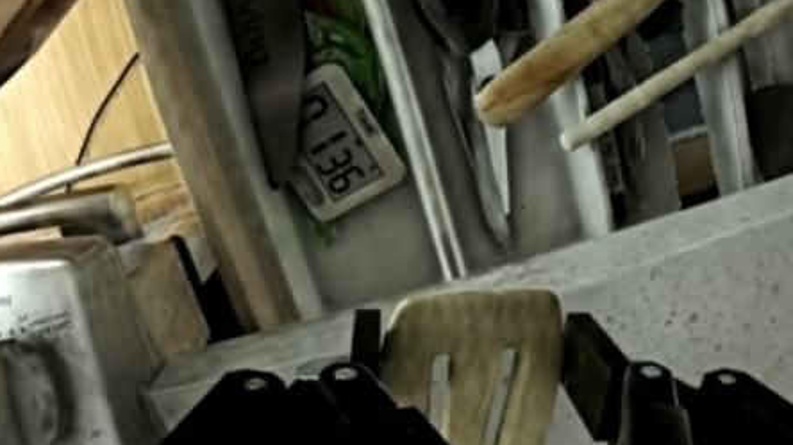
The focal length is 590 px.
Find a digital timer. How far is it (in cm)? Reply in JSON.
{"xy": [334, 118], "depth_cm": 32.5}
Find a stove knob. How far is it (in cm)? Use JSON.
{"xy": [24, 426], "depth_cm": 19.8}
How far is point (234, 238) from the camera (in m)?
0.295
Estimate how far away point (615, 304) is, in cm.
20.9
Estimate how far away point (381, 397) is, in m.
0.110
